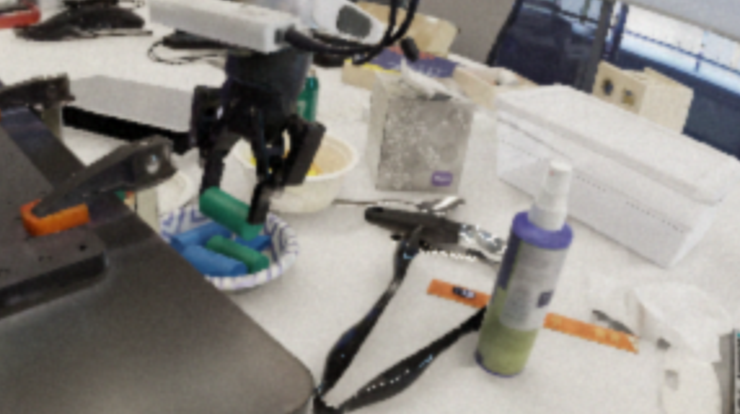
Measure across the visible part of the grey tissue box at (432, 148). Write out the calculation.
Physical size ≈ 15.3 cm
Edges: (427, 193), (440, 78)
Size in the image = sqrt((440 - 427)^2 + (193 - 78)^2) = 116 px
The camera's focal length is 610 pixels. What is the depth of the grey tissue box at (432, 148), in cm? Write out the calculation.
Depth = focal length * physical size / size in the image = 610 * 15.3 / 116 = 80.5 cm
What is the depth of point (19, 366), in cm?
26.0
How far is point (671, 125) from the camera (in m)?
0.996
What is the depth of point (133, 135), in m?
0.844
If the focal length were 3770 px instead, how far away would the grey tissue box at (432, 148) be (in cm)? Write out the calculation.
Depth = focal length * physical size / size in the image = 3770 * 15.3 / 116 = 497.2 cm
